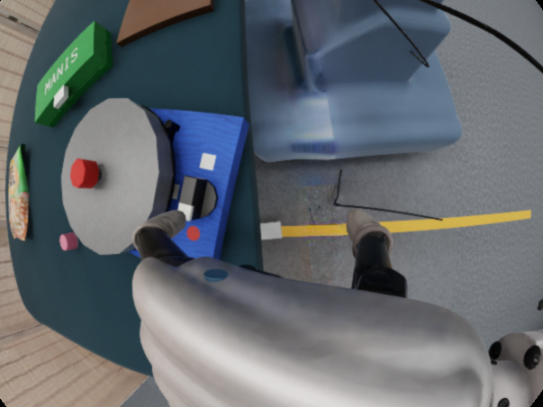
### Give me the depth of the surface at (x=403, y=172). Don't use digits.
Eight hundred eighty-two millimetres

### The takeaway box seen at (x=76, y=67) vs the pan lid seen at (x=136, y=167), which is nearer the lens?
The pan lid

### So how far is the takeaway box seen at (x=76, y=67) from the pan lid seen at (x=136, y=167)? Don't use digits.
Two hundred thirty-one millimetres

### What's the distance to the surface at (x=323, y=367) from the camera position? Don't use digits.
Thirty millimetres

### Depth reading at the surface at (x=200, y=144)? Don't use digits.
Two hundred two millimetres

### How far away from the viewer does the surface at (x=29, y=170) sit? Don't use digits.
Two hundred eighty-five millimetres

